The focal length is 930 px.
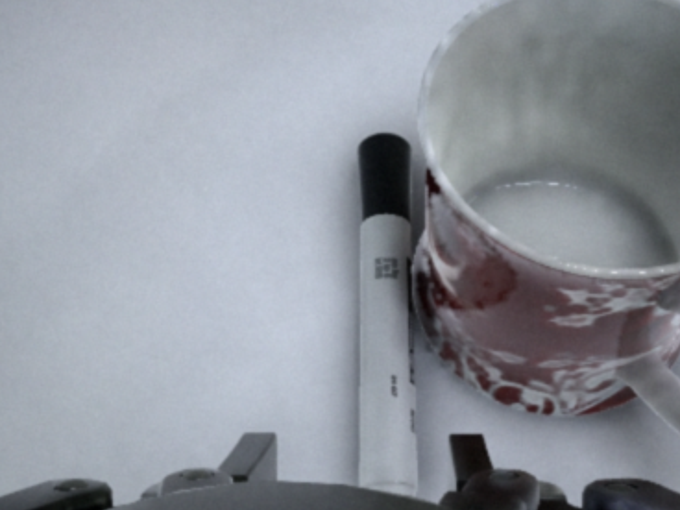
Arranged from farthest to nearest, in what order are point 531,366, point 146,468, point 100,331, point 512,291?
1. point 100,331
2. point 146,468
3. point 531,366
4. point 512,291

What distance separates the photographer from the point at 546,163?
316 millimetres

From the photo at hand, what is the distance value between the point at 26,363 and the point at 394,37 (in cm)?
18.1

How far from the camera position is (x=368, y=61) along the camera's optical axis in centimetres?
36.1

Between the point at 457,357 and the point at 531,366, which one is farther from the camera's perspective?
the point at 457,357

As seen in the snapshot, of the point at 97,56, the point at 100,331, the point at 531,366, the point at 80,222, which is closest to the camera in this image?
the point at 531,366

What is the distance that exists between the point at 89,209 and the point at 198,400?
0.084 meters

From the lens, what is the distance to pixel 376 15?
0.373 metres

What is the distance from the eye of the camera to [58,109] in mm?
357

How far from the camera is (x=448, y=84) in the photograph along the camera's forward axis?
24.7 cm

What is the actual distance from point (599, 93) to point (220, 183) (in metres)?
0.136

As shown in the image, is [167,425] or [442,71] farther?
[167,425]

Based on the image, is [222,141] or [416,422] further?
[222,141]

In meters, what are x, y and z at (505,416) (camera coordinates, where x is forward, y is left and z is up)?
(0.286, -0.051, -0.050)

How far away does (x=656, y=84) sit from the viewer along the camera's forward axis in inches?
10.43

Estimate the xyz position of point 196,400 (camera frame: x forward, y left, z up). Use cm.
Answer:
(29.6, 4.4, -4.5)

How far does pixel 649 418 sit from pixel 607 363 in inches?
1.54

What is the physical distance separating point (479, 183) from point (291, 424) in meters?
0.102

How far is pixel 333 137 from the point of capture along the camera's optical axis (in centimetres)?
34.4

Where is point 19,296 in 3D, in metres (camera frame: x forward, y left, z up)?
(0.318, 0.106, -0.014)

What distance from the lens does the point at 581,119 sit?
0.957 feet

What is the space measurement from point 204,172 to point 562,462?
0.160 metres

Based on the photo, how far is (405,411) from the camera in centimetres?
27.3
